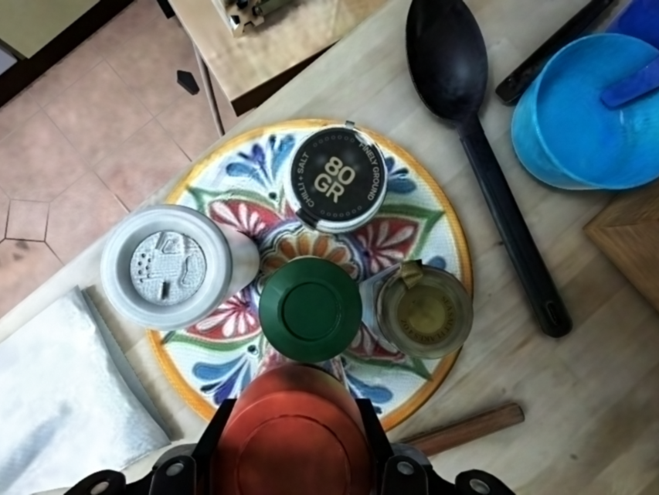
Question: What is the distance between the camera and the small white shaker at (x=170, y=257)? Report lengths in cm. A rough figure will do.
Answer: Around 10 cm.

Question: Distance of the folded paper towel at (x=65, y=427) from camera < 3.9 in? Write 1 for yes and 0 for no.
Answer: 0

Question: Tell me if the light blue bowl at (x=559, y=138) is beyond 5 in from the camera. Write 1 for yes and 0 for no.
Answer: 1

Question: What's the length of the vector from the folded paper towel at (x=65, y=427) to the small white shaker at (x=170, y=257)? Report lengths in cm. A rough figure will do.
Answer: approx 22 cm

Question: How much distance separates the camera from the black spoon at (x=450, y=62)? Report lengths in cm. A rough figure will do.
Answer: The black spoon at (x=450, y=62) sits about 23 cm away.

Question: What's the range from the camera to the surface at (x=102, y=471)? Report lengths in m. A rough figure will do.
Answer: It's roughly 0.07 m from the lens.

